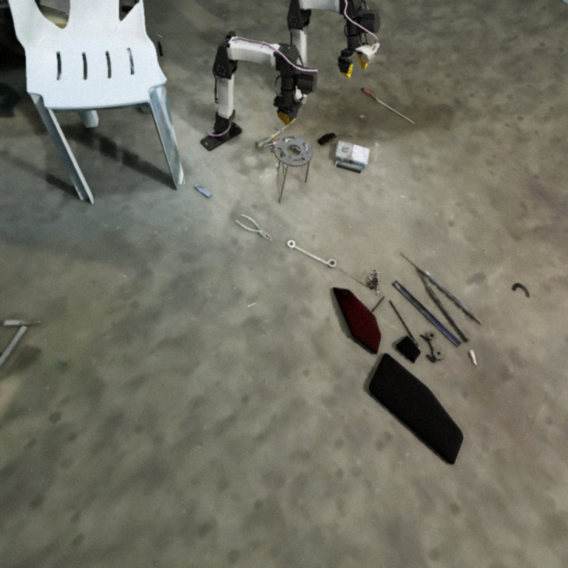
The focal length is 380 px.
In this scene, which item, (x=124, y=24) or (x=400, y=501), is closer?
(x=400, y=501)

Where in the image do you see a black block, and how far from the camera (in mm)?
[405, 347], 1404 mm

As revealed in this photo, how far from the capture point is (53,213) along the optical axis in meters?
1.484

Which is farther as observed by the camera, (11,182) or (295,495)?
(11,182)

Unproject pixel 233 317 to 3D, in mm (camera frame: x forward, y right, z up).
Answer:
(1402, -188, -125)

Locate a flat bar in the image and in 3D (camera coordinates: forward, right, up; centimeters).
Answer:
[401,290], at (152.7, 47.5, -2.5)

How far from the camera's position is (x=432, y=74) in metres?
2.113

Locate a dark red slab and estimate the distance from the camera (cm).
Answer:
[364, 335], 139.3 cm

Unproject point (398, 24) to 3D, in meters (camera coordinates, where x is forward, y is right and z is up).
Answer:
(2.265, 0.683, 1.555)

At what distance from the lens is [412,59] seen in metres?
2.145

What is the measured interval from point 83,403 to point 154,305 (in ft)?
1.274

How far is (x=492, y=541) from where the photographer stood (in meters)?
1.208

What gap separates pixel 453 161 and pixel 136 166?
148.9 centimetres

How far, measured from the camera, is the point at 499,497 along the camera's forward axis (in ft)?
4.146

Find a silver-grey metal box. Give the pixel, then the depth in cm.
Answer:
(350, 156), 173.9 cm

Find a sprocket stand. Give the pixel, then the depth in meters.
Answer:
(278, 145), 1.501 meters

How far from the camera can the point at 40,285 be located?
4.468 feet

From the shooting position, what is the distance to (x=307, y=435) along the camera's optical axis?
4.162 ft

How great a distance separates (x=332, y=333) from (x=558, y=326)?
0.957m

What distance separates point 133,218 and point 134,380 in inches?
25.37

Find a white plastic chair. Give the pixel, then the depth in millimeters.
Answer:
(135,81), 1238 millimeters

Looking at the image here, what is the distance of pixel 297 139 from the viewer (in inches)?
60.09
